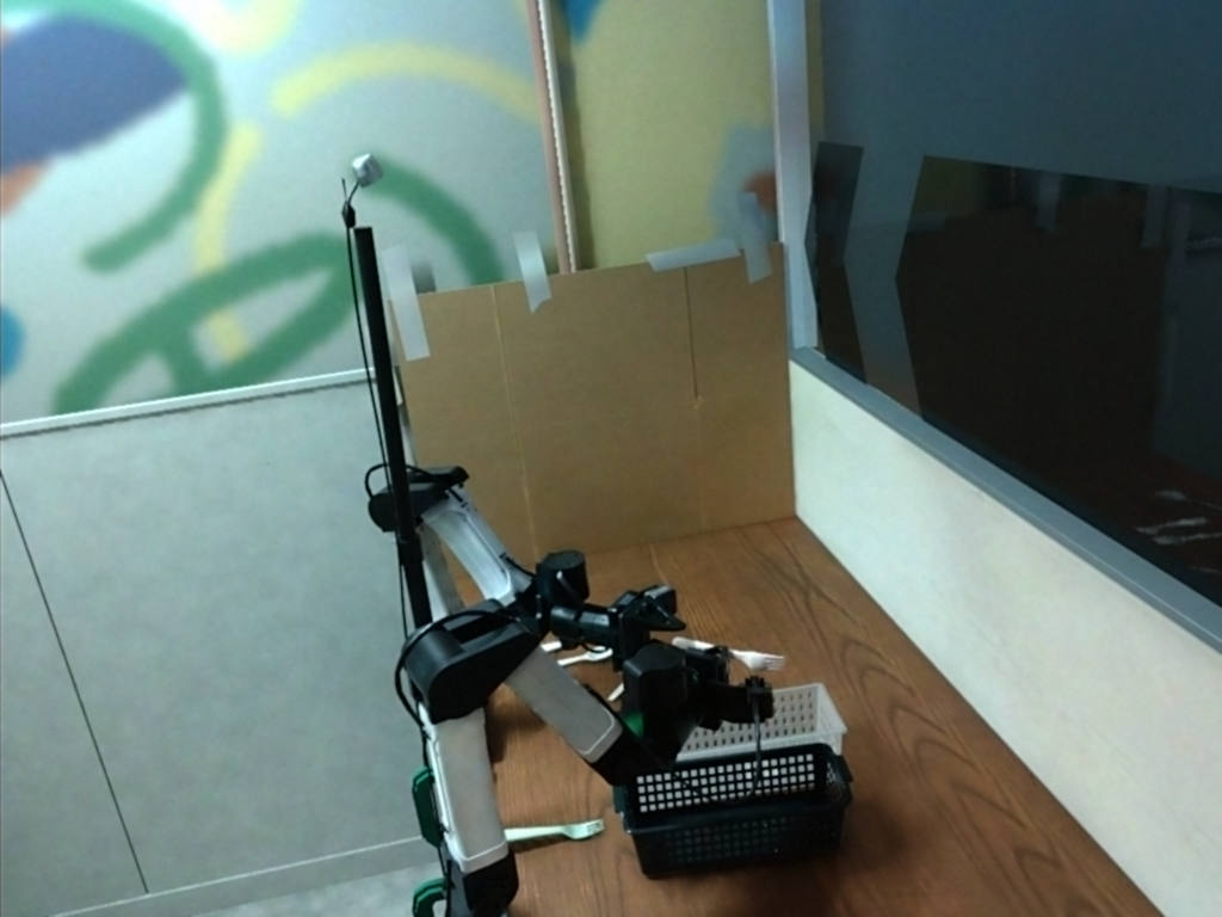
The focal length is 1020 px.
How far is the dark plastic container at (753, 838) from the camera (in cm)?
129.7
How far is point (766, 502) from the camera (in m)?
2.242
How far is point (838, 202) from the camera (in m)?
1.841
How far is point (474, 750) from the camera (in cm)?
106.6
